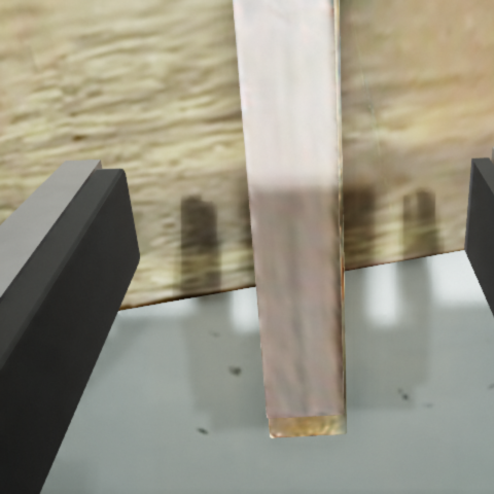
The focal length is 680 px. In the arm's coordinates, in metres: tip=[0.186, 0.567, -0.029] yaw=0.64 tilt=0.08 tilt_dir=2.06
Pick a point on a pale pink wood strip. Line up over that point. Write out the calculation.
Pale pink wood strip: at (285, 69)
Going straight down, the gripper lands at: (298, 102)
Offset right in the picture ≈ -0.002 m
Offset up in the picture ≈ 0.007 m
Picture right, in the arm's axes = (cos(yaw), sin(yaw)) = (cos(0.64), sin(0.64)) = (0.802, 0.597)
Picture up, in the arm's axes = (-sin(yaw), cos(yaw)) = (-0.597, 0.802)
Move = offset right × picture right + offset up × picture up = -0.002 × (0.802, 0.597) + 0.007 × (-0.597, 0.802) = (-0.006, 0.004) m
Goal = tip + move = (0.186, 0.567) + (-0.006, 0.004) = (0.180, 0.571) m
Length of the move = √((-0.006)² + 0.004²) = 0.007 m
Lined up already (within 0.02 m)? 0.007 < 0.02, so yes
